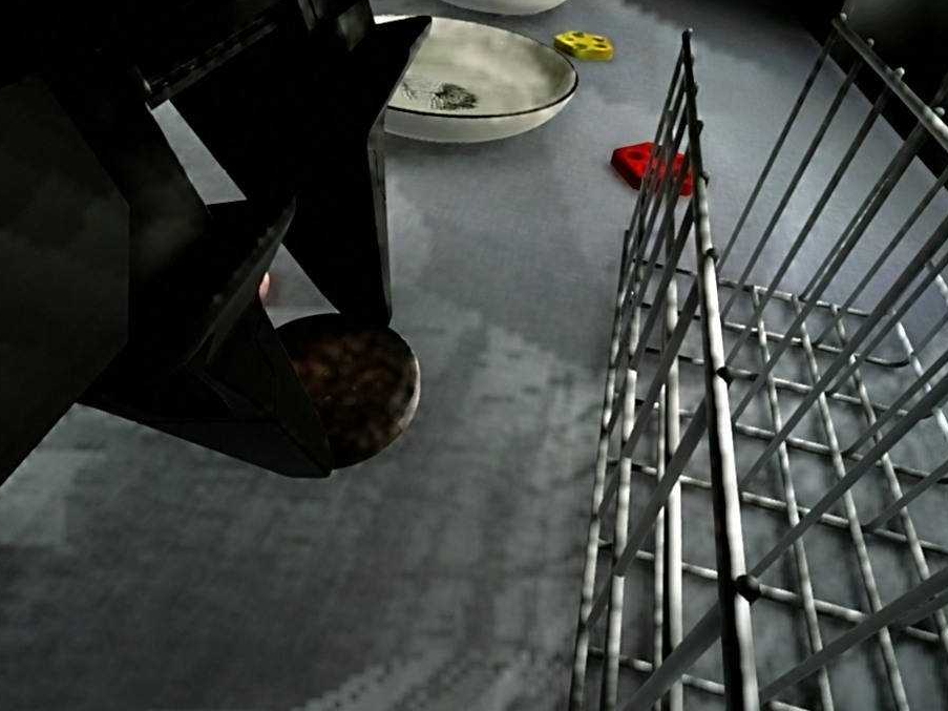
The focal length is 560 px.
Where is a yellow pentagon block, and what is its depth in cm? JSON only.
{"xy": [603, 48], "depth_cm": 49.1}
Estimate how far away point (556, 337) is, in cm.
22.3
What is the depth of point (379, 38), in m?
0.125
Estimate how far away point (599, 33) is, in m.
0.558
